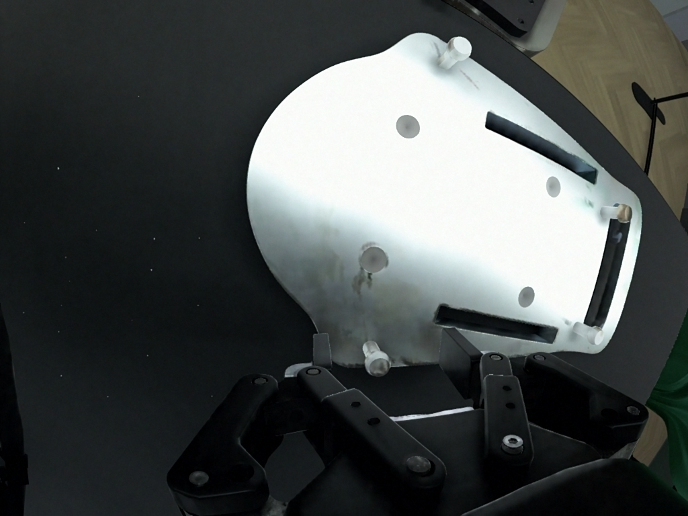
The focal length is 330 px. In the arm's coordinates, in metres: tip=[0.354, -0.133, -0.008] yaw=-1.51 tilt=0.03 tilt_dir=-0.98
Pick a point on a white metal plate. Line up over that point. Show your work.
White metal plate: at (416, 156)
Spot straight below the gripper: (382, 340)
Offset right in the picture ≈ 0.018 m
Offset up in the picture ≈ 0.095 m
Picture right, in the arm's axes = (cos(yaw), sin(yaw)) = (cos(-1.51), sin(-1.51)) = (0.061, -0.998)
Picture up, in the arm's axes = (-sin(yaw), cos(yaw)) = (0.998, 0.061)
Move = offset right × picture right + offset up × picture up = 0.018 × (0.061, -0.998) + 0.095 × (0.998, 0.061) = (0.096, -0.012) m
Goal = tip + move = (0.354, -0.133) + (0.096, -0.012) = (0.450, -0.145) m
Length of the move = √(0.096² + (-0.012)²) = 0.097 m
Lined up already (within 0.02 m)? 0.097 ≥ 0.02, so no
